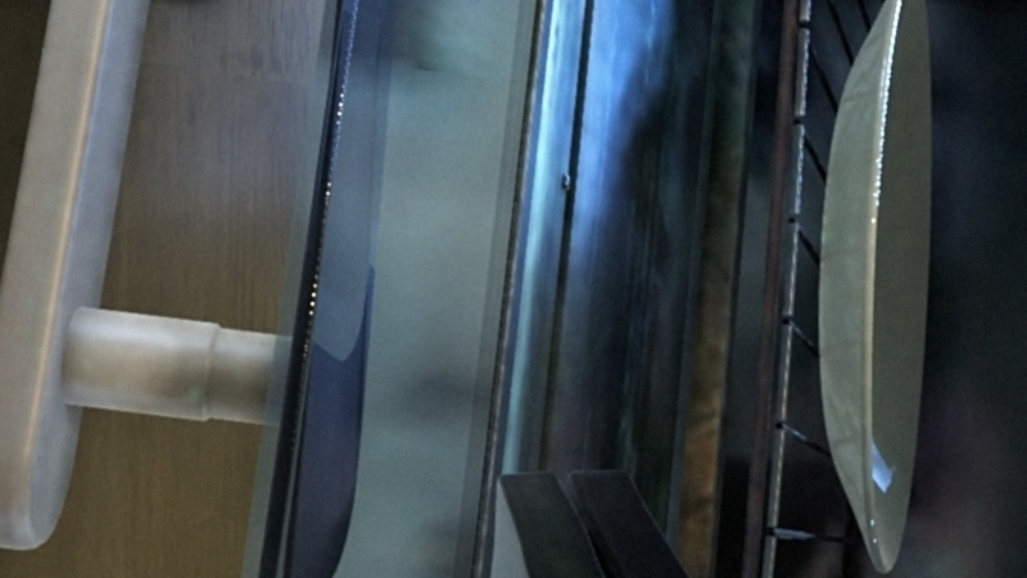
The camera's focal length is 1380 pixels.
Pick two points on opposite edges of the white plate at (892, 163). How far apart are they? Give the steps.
Physical size ≈ 13.5 cm
Opposite edges: (863, 536), (885, 1)
Size in the image = √((885 - 863)² + (536 - 1)²) = 535 px
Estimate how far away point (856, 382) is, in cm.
32.6
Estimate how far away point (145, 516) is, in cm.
24.7
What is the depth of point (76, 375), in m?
0.17
